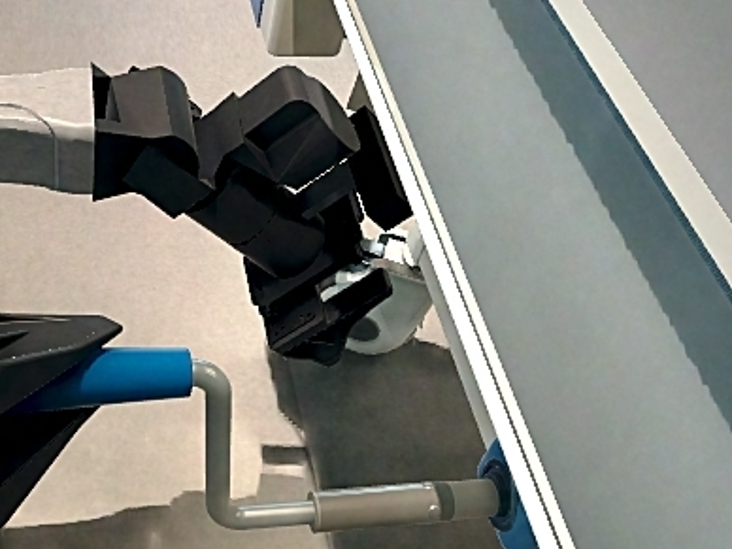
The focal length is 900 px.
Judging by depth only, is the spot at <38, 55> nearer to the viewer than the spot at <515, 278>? No.
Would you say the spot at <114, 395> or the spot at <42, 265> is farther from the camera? The spot at <42, 265>.
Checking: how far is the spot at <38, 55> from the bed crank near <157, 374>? 41.7 inches.
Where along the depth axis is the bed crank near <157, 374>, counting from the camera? 13.4 inches.
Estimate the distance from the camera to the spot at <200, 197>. 21.9 inches.
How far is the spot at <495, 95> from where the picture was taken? 13.8 inches.
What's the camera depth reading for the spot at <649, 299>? 10.5 inches.
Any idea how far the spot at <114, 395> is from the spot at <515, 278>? 6.2 inches.
